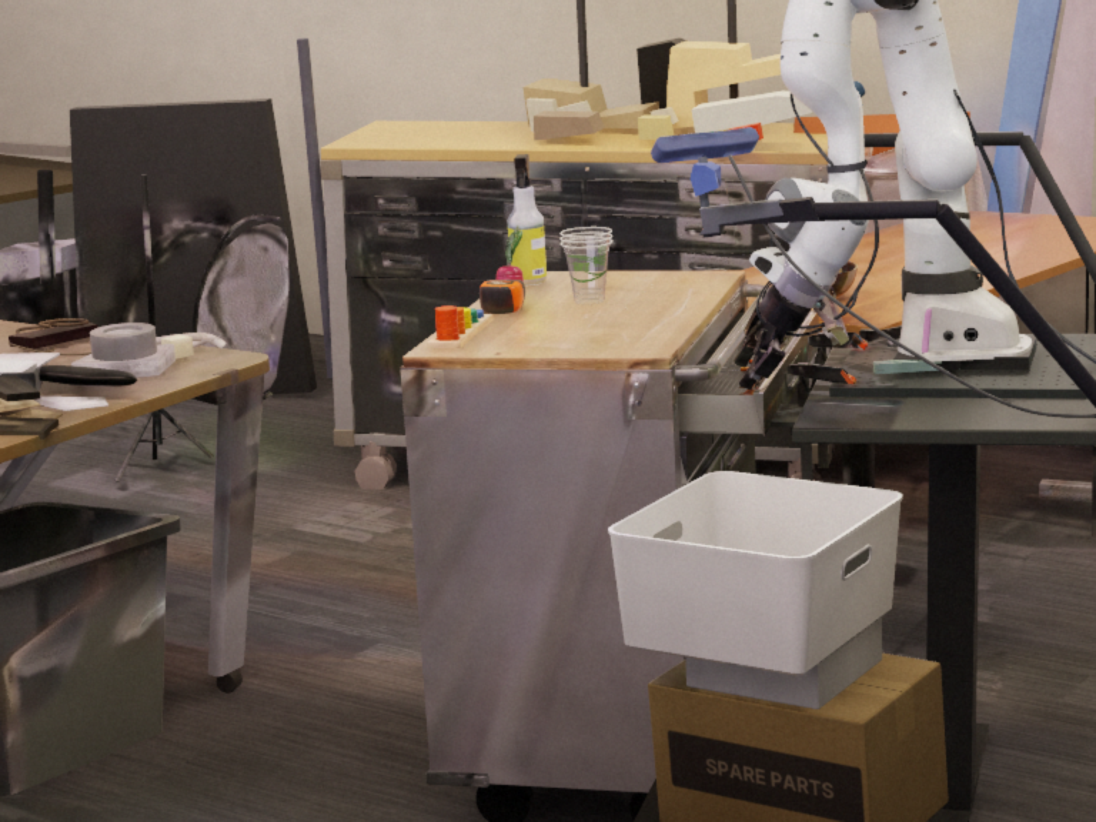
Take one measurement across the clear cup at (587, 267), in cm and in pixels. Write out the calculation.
Physical span ≈ 10.6 cm
Edge pixels: (586, 247), (591, 303)
Span in pixels = √((591 - 586)² + (303 - 247)²) = 56 px
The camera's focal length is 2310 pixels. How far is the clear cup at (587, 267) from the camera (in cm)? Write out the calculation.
Depth = focal length · physical span / span in pixels = 2310 · 10.6 / 56 = 437.2 cm
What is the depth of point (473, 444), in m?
3.83
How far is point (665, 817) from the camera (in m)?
2.83
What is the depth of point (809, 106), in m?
3.68
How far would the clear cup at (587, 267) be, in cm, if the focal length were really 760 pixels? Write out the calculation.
Depth = focal length · physical span / span in pixels = 760 · 10.6 / 56 = 143.9 cm
